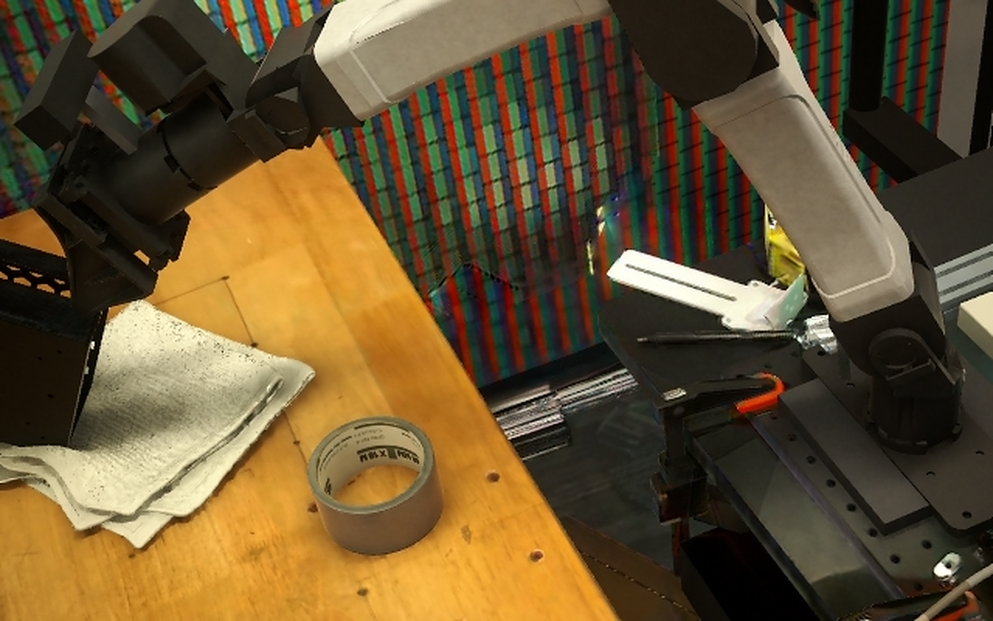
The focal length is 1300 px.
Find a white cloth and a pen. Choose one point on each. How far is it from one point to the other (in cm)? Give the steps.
White cloth: pixel (148, 471), depth ≈ 98.3 cm
Pen: pixel (782, 337), depth ≈ 105.6 cm
Offset across the image ≈ 50.6 cm
Depth offset = 105.6 − 98.3 = 7.3 cm
Total distance = √(offset across the image² + depth offset²) = √(50.6² + 7.3²) = 51.1 cm
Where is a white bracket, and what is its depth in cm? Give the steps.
Location: (754, 308)
Edge pixels: (608, 279), (803, 307)
Apparent size = √((803 − 608)² + (307 − 279)²) = 197 px
True size ≈ 17.2 cm
Depth = focal length × true size ÷ apparent size = 1300 × 17.2 ÷ 197 = 113.5 cm
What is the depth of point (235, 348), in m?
1.080
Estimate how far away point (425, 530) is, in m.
0.909
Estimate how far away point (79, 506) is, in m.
0.969
